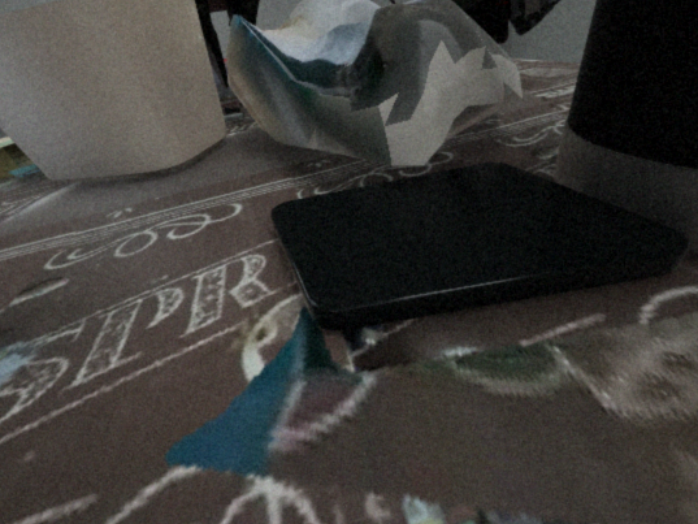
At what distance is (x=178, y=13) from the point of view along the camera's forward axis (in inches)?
7.89

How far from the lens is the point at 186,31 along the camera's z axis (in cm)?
20.9

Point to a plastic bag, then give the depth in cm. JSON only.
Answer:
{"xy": [333, 61], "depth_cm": 14.5}

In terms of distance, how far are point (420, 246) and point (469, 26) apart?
0.094m

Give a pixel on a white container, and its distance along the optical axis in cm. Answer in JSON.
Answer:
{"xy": [65, 66], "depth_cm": 17.1}

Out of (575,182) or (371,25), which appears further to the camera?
(371,25)

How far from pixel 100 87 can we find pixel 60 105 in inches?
1.38

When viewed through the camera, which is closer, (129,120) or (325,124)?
(325,124)

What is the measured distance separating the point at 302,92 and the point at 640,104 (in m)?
0.123

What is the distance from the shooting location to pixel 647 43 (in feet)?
0.245

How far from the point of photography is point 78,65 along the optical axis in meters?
0.170

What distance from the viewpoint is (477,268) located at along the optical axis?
8.3cm

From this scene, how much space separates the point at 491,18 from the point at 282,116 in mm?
602

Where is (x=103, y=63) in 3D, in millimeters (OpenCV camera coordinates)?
(-135, -111, 170)

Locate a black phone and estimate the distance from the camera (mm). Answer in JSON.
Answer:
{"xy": [525, 213], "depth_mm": 99}

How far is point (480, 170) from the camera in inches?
5.02

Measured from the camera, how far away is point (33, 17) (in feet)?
0.510

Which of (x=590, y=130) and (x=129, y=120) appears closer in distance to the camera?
(x=590, y=130)

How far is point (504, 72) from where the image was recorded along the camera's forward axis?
0.459ft

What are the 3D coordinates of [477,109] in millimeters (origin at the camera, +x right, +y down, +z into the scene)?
(51, -60, 119)
